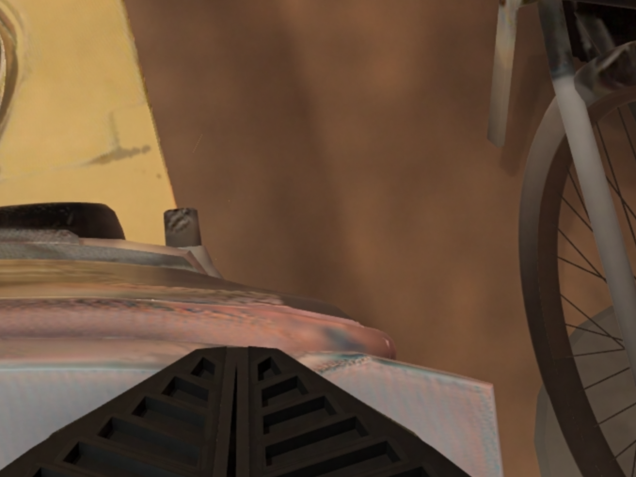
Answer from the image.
what depth is the black bicycle at (590,4) at
(in millimeters) ~1087 mm.
what depth is the spot at pixel (590,421) at
(in millimeters) ~1230 mm.
what depth is the spot at pixel (542,9) at
(in millimeters) ~1063 mm.
what depth is the spot at pixel (56,401) at
(in millimeters) ~151 mm.
what depth is the spot at pixel (9,293) at
(in millimeters) ~177 mm.
